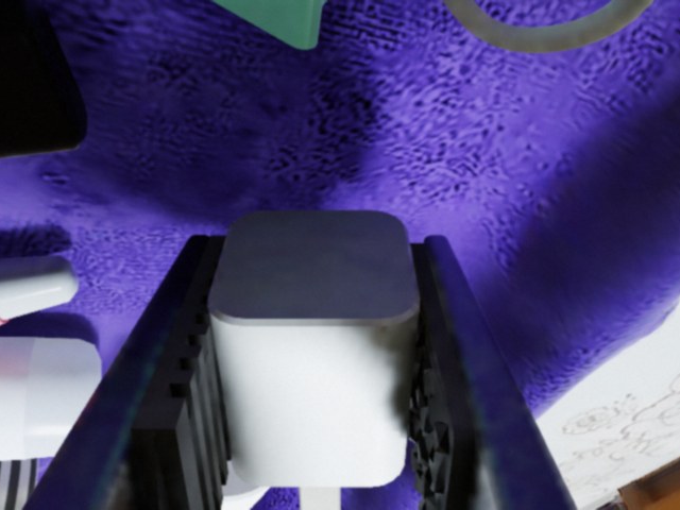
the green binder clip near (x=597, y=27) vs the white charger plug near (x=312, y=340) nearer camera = green binder clip
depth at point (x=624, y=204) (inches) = 4
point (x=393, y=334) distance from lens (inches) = 3
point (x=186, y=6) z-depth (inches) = 3
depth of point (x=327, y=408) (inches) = 3
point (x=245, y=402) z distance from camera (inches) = 3
